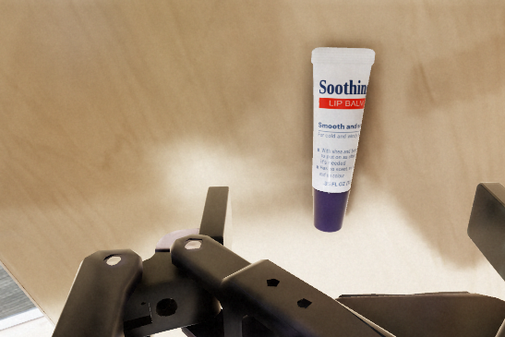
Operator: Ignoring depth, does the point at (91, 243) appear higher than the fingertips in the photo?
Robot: no
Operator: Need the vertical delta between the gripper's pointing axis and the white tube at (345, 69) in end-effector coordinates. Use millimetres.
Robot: up 38 mm
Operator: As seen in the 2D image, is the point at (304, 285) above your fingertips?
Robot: no
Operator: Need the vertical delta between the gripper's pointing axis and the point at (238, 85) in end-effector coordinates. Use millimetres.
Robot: up 30 mm
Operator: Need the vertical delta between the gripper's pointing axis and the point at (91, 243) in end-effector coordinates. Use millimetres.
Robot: down 53 mm
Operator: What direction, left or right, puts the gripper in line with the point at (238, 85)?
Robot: left
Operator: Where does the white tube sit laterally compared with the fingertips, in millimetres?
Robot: right 5 mm
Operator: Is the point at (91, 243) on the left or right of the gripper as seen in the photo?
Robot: left
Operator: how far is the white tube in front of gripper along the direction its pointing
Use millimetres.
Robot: roughly 47 mm
